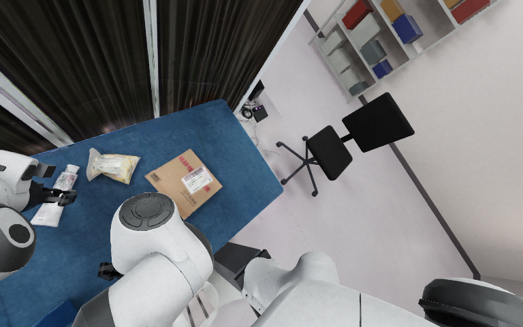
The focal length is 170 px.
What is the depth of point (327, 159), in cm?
156.9
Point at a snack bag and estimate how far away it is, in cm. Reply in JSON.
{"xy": [123, 169], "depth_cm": 61.6}
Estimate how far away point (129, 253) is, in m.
0.26
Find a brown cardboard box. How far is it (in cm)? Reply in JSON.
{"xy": [188, 175], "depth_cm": 66.2}
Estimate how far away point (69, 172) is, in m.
0.55
